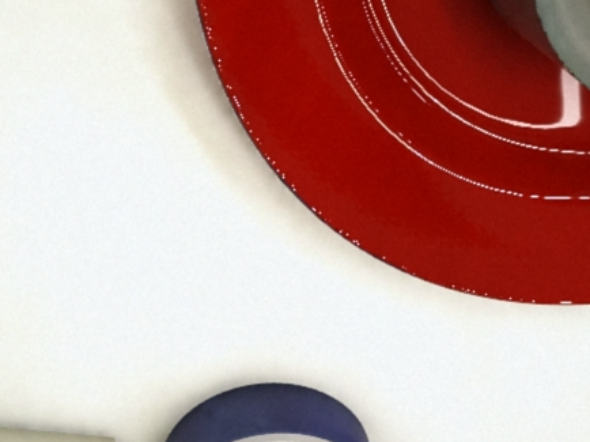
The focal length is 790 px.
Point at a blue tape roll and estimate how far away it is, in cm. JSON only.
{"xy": [350, 439], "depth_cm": 29.1}
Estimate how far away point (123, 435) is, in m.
0.313
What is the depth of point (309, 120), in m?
0.238
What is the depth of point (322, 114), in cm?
23.9
